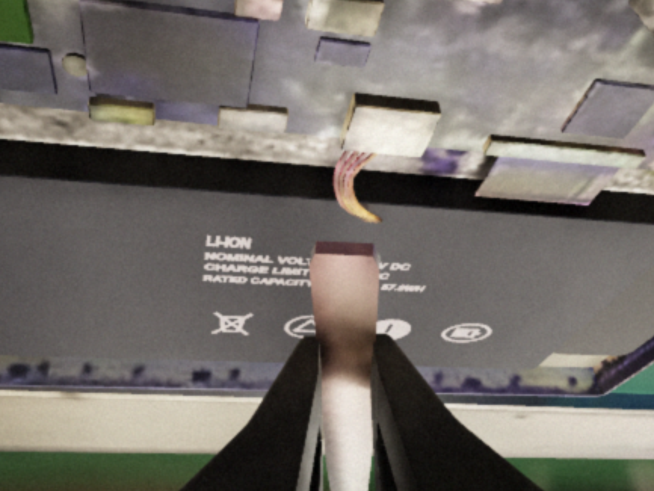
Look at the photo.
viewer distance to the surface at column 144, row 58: 4.4 in
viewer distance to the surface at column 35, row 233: 5.7 in
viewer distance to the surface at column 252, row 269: 6.4 in
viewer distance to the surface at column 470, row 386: 9.4 in
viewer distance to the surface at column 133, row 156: 5.4 in
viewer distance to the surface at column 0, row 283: 6.3 in
